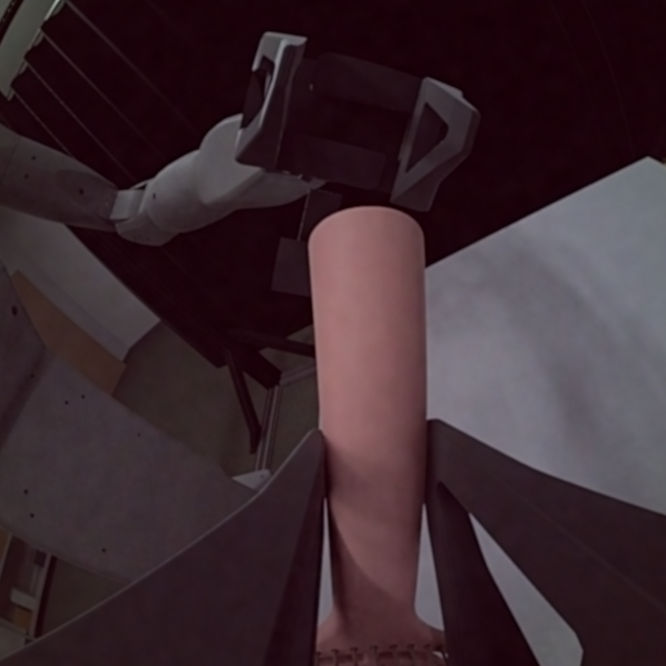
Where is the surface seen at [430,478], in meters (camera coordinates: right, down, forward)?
(0.021, 0.032, 0.067)

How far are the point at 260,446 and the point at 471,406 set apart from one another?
1.223 m

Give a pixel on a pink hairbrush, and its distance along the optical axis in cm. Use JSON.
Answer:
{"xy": [358, 474], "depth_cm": 6.2}

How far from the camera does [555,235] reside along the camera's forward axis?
0.290 m

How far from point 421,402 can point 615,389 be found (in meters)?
0.206

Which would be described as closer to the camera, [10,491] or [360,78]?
[360,78]

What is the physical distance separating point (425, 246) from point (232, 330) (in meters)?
0.876

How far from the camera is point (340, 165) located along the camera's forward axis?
151 millimetres

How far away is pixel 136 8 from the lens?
2.242 ft

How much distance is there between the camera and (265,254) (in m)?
1.457

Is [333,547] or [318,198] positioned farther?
[318,198]

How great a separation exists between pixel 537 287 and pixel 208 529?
1.431 feet

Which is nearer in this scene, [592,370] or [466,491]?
[466,491]

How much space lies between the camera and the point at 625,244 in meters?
0.225

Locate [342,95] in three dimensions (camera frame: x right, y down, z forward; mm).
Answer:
(5, -116, 137)

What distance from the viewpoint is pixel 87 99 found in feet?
3.036

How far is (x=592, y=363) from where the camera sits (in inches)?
7.67

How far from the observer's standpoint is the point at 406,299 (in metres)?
0.068
